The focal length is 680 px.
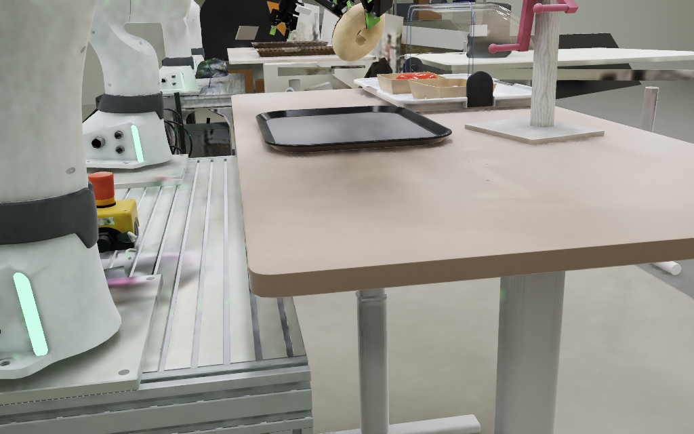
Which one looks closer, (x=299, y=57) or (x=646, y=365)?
(x=646, y=365)

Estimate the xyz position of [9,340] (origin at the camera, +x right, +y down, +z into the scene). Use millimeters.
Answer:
(-288, 106, 580)

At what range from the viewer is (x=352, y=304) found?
2614 mm

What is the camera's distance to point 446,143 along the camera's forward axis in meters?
0.950

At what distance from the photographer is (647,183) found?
2.325ft

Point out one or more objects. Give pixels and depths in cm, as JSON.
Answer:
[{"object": "stand", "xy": [545, 30], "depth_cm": 96.8}, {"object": "pink angular bar", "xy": [527, 16], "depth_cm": 96.8}, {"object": "black tray", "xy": [314, 136], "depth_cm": 101.0}]

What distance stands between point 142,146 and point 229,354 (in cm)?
82.8

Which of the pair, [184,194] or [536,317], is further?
[184,194]

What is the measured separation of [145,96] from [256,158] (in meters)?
0.583

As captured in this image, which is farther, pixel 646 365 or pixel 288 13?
pixel 288 13

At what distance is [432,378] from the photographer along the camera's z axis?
2.078m

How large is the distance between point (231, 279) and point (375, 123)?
1.331 feet

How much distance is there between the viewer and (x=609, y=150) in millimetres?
871

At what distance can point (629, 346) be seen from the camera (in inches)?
87.87

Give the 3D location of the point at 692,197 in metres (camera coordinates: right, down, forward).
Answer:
(0.332, -0.019, 0.652)

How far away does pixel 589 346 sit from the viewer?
7.347 feet

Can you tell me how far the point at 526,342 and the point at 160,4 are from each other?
39.25 inches

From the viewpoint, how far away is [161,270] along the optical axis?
0.871 m
